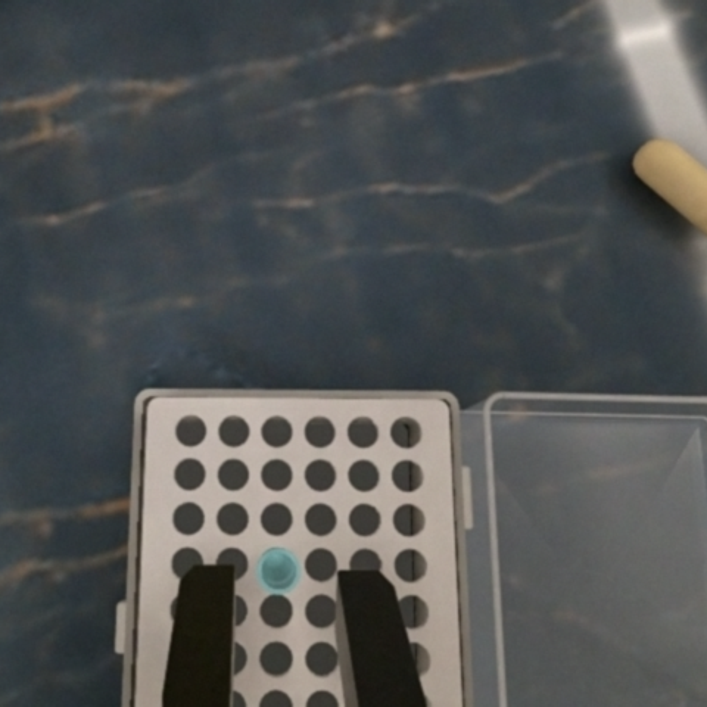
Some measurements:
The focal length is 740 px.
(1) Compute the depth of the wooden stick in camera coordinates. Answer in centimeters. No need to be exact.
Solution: 24 cm
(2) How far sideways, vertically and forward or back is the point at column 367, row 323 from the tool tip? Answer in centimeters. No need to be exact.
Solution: 3 cm right, 3 cm up, 11 cm forward
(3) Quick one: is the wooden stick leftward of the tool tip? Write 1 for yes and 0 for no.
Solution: 0
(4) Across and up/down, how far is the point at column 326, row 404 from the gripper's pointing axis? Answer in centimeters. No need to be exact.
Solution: 1 cm right, 3 cm up
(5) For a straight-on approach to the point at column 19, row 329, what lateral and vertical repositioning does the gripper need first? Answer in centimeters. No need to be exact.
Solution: 9 cm left, 3 cm up
